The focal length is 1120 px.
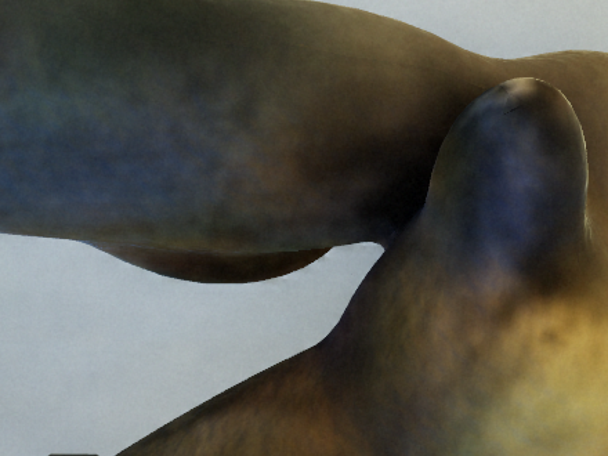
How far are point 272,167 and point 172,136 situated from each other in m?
0.011

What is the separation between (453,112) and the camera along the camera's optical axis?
0.414 ft

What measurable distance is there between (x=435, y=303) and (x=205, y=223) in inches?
1.08

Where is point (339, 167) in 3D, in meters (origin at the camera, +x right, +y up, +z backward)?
(0.004, 0.007, -0.123)

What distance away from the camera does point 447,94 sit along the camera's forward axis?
12.6cm

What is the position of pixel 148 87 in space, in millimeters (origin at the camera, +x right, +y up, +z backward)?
(-16, 15, -118)

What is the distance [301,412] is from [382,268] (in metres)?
0.018

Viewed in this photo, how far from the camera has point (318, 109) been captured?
12.1 centimetres

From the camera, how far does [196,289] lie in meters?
0.202

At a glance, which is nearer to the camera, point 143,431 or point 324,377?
point 324,377

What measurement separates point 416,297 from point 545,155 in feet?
0.066

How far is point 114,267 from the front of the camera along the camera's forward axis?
0.199 m

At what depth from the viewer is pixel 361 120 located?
0.123 m

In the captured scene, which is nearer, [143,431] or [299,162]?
[299,162]

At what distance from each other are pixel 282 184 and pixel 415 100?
0.058 ft

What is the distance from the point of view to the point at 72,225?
4.96 inches

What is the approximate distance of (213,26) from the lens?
12.0cm

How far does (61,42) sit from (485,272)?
5.0cm

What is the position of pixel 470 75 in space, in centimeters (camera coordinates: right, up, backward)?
(1.9, 1.8, -12.8)

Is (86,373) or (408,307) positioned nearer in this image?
(408,307)

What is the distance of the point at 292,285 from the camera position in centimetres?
20.3
